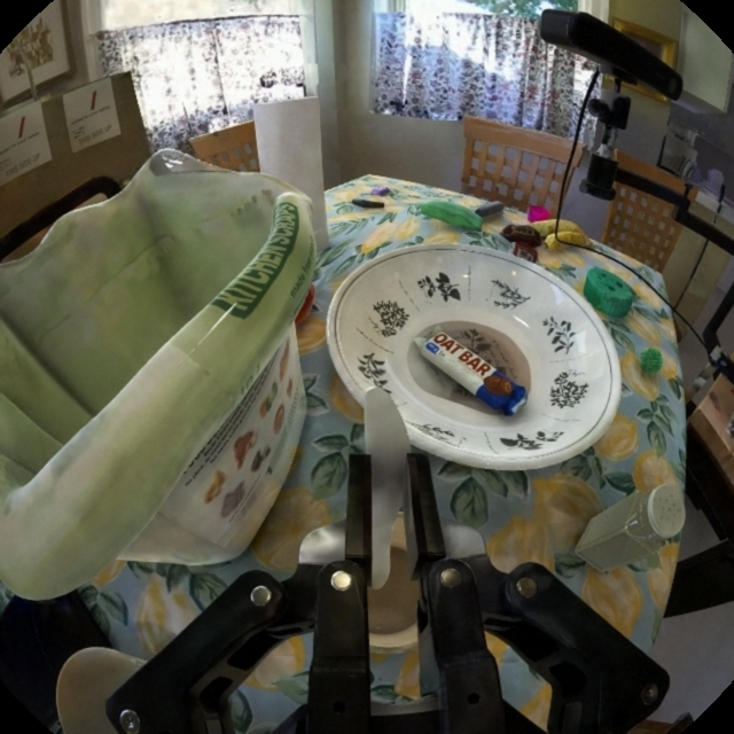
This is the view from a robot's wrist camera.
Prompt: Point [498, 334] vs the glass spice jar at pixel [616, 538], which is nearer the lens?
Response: The glass spice jar at pixel [616, 538].

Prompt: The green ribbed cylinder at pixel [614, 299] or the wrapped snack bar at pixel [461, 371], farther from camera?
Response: The green ribbed cylinder.

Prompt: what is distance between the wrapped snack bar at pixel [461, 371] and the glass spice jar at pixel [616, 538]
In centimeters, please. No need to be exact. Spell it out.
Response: Twenty-two centimetres.

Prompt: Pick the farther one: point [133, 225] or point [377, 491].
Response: Point [133, 225].

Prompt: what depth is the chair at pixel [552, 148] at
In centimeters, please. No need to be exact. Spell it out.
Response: Seventy-eight centimetres.

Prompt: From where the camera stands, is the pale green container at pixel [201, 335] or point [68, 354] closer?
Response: The pale green container at pixel [201, 335].

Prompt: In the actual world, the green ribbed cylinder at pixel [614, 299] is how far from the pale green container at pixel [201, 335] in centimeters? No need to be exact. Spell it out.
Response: Fifty-seven centimetres.

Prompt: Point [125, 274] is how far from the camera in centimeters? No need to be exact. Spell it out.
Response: Twenty-one centimetres.

